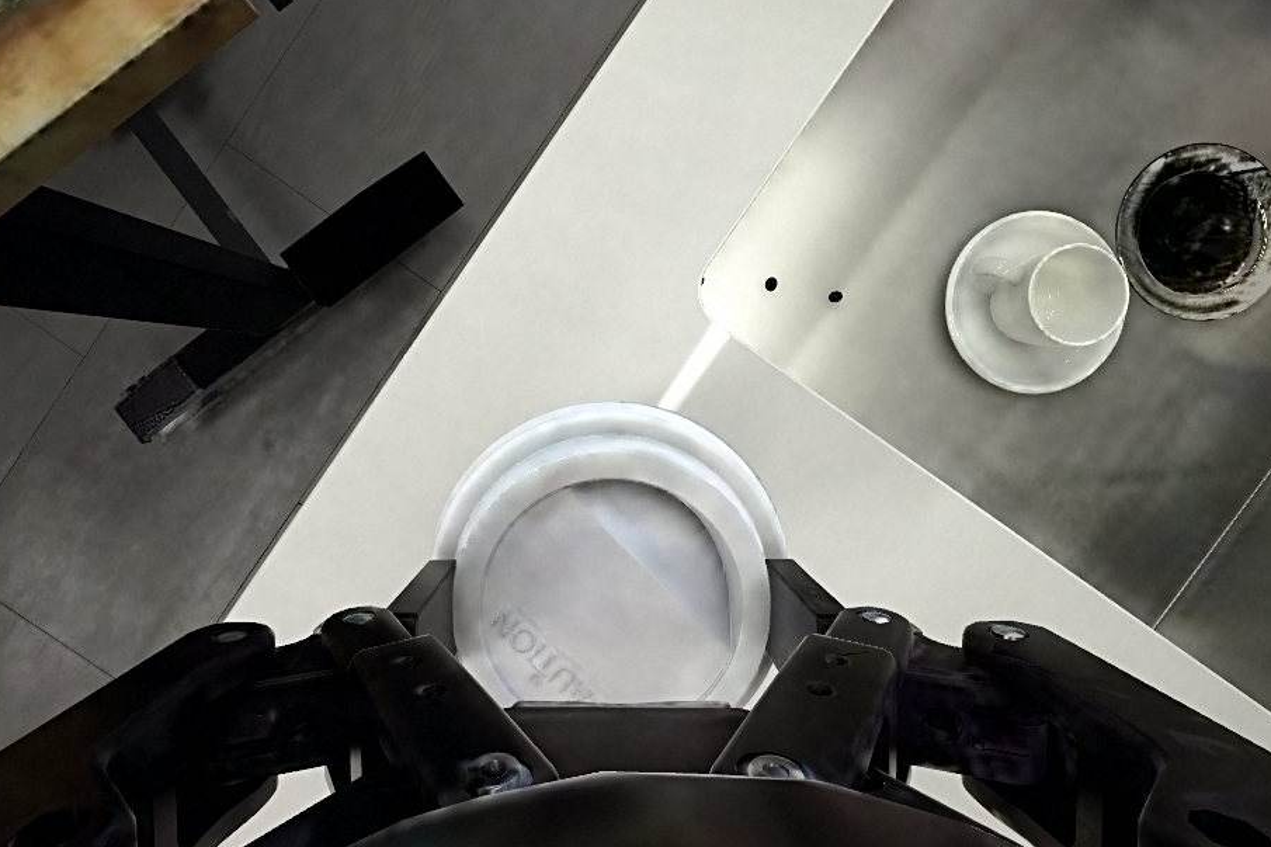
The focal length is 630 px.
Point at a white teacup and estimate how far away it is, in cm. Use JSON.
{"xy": [1058, 285], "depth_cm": 42.6}
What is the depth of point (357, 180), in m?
1.124
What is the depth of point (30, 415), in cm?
114.0
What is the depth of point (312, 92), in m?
1.117
